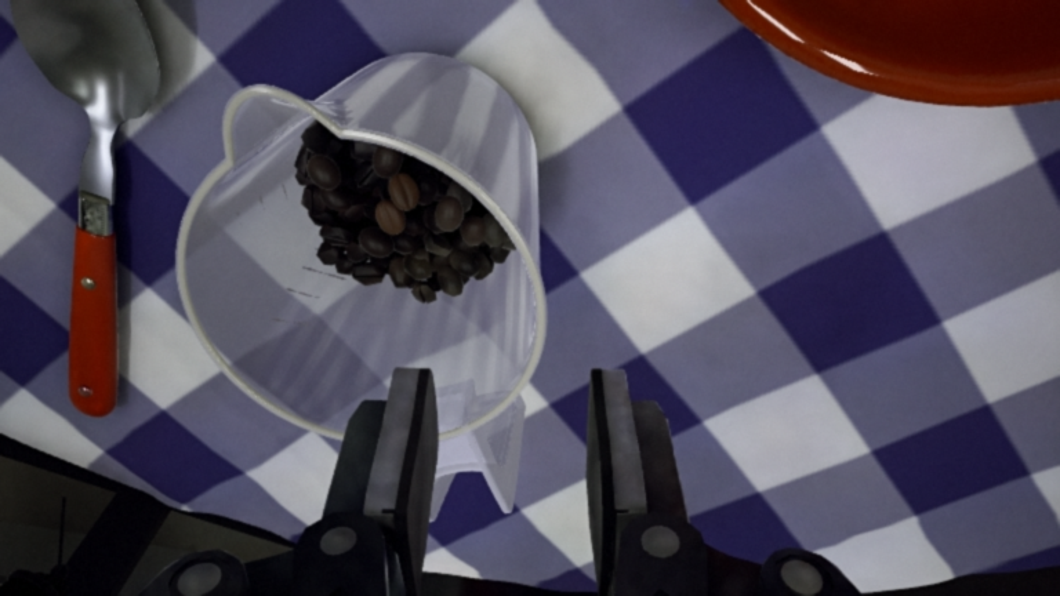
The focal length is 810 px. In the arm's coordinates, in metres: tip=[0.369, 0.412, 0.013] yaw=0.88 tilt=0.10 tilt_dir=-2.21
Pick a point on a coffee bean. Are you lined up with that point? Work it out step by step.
Coffee bean: pixel (406, 185)
Where the gripper would land: (534, 272)
Gap right in the picture ≈ -0.036 m
Gap up in the picture ≈ 0.012 m
Picture right, in the arm's axes = (cos(yaw), sin(yaw)) = (cos(0.88), sin(0.88)) = (0.637, 0.771)
Picture up, in the arm's axes = (-sin(yaw), cos(yaw)) = (-0.771, 0.637)
Move = gap right * picture right + gap up * picture up = -0.036 * (0.637, 0.771) + 0.012 * (-0.771, 0.637) = (-0.032, -0.020) m
Target = tip + move = (0.369, 0.412) + (-0.032, -0.020) = (0.337, 0.392) m
Length of the move = sqrt((-0.032)^2 + (-0.020)^2) = 0.038 m
Lined up (within 0.02 m)? 0.038 >= 0.02, so no
